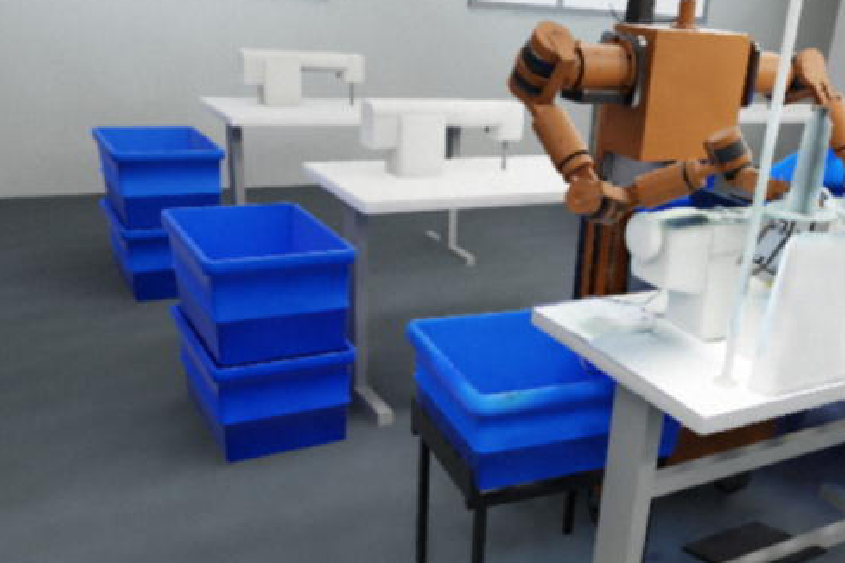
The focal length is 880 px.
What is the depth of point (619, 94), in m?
2.014
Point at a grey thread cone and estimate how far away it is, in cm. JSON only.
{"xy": [809, 173], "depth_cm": 133.1}
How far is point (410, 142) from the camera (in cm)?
270.1
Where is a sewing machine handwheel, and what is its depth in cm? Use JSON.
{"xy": [648, 240], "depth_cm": 157.9}
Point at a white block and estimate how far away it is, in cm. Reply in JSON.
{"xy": [823, 320], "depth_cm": 144.7}
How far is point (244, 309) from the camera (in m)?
2.321
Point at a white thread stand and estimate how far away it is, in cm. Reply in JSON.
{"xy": [790, 28], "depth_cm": 126.4}
